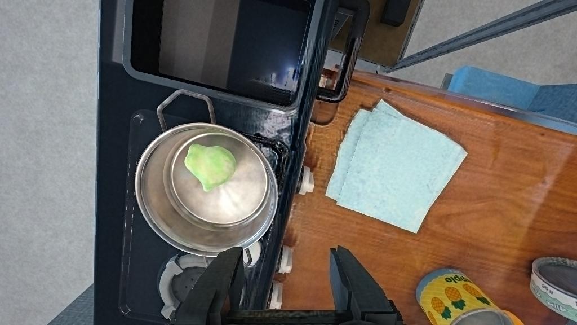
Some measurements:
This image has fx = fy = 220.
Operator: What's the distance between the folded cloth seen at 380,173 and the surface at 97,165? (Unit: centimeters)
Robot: About 26.4 centimeters apart.
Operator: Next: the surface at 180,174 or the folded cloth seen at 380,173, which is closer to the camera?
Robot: I'd say the surface at 180,174.
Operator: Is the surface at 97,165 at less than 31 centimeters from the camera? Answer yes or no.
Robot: yes
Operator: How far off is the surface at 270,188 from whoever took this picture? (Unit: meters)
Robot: Maybe 0.183 meters.
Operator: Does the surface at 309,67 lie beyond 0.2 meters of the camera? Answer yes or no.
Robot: no
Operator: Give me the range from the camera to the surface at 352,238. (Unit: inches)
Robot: Approximately 10.1 inches.
